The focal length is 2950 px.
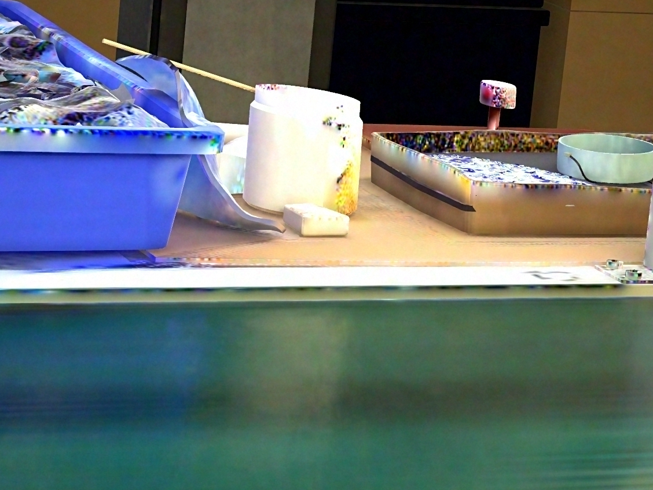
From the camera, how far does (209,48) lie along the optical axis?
2211 mm

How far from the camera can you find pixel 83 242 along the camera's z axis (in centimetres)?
168.2

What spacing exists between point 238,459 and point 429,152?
639mm

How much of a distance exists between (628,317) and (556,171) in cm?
26.7

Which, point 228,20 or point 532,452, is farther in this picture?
point 228,20

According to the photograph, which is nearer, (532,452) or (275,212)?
(532,452)

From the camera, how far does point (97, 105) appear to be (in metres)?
1.708

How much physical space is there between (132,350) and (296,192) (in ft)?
1.031

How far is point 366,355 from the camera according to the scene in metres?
1.557

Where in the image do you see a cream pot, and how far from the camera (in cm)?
(300, 132), 180.6 cm

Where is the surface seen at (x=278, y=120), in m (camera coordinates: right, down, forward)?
(-0.029, -0.077, 1.809)

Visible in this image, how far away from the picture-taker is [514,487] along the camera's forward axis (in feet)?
4.448

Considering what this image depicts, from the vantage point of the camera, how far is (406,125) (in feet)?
6.959

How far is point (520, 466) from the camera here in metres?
1.389

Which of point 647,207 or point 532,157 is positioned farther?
point 532,157

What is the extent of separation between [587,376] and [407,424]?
15.7 cm

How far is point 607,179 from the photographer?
191.8 cm

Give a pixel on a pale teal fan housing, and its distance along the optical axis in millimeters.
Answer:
(625, 153), 1974 millimeters

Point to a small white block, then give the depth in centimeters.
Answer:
(335, 221), 177.7 centimeters

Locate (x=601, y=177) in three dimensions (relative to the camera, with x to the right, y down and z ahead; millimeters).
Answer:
(179, -44, 1918)
